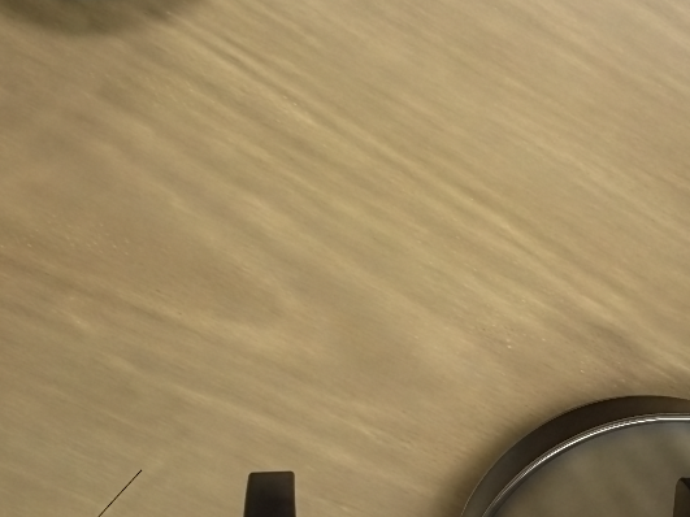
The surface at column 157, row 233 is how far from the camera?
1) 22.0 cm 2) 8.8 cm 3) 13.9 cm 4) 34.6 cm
4
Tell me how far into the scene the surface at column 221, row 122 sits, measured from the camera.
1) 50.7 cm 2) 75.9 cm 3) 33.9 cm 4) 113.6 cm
3
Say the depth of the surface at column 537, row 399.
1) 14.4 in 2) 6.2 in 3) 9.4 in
1
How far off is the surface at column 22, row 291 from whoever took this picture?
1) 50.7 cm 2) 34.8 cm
2
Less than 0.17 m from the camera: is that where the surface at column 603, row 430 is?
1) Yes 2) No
2
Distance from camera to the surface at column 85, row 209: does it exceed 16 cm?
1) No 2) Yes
2
